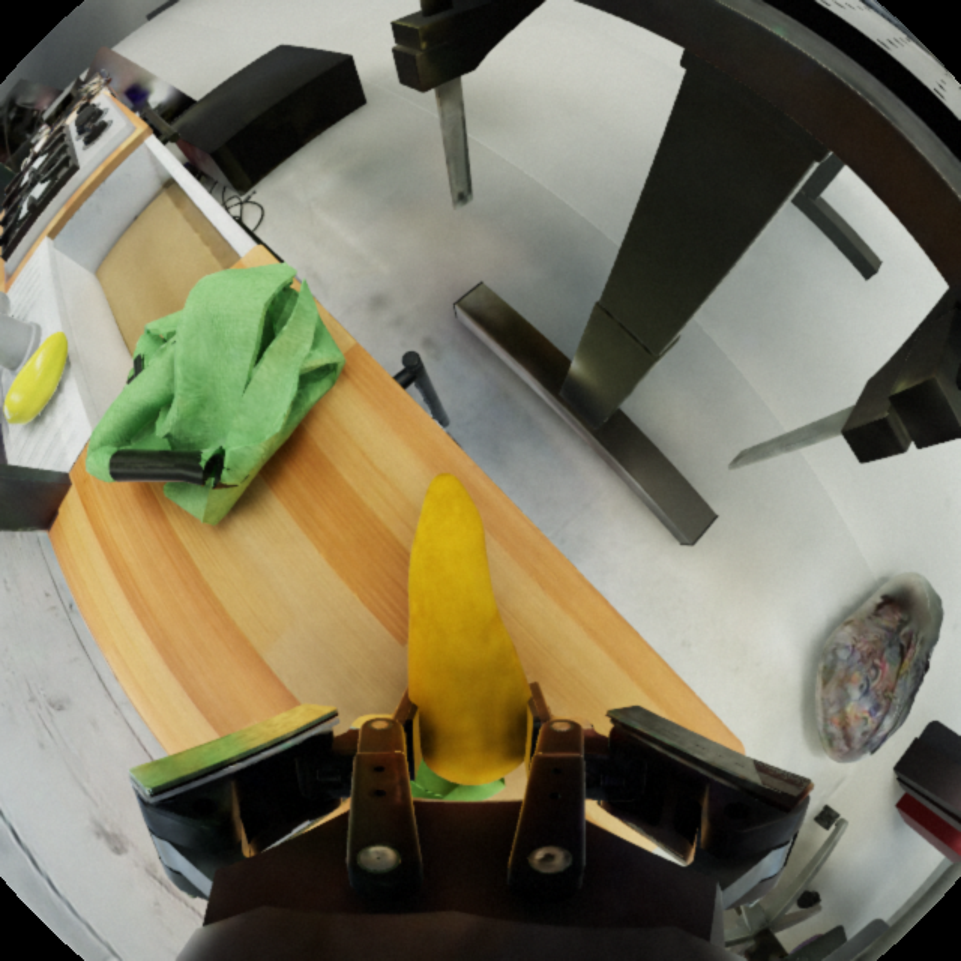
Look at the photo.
If the end effector wanted to touch the green cloth at pixel (207, 433), how should it shift along each of its own axes?
(A) 117 mm to the right; 105 mm down; 6 mm forward
(B) 117 mm to the right; 105 mm up; 6 mm forward
(C) 117 mm to the left; 105 mm up; 6 mm forward
(D) 117 mm to the left; 105 mm down; 6 mm forward
(C) 117 mm to the left; 105 mm up; 6 mm forward
Which way, and how far, should the hand shift sideways to be centered on the yellow banana at pixel (42, 368)?
(A) 300 mm to the left
(B) 300 mm to the right
(A) 300 mm to the left
Which one, up or down in the camera frame, makes the tool point straight at the yellow banana at pixel (42, 368)?
(A) up
(B) down
(A) up
